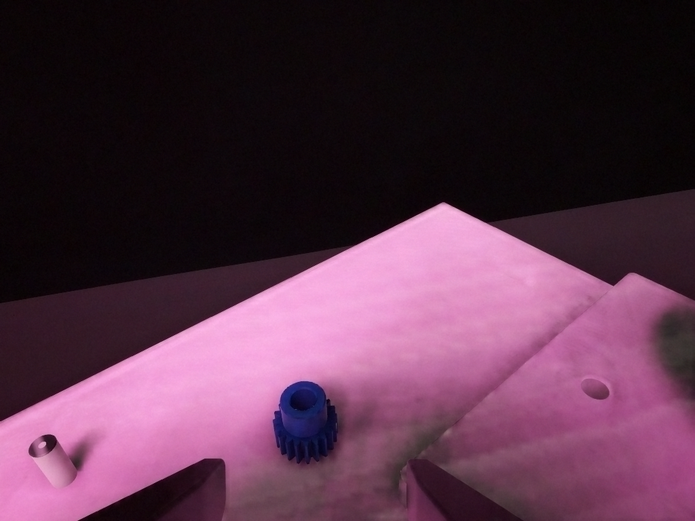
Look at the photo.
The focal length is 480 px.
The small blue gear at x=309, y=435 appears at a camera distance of 15.6 centimeters.
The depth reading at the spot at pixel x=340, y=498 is 15.1 centimeters.
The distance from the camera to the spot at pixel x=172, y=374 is 19.1 centimeters.
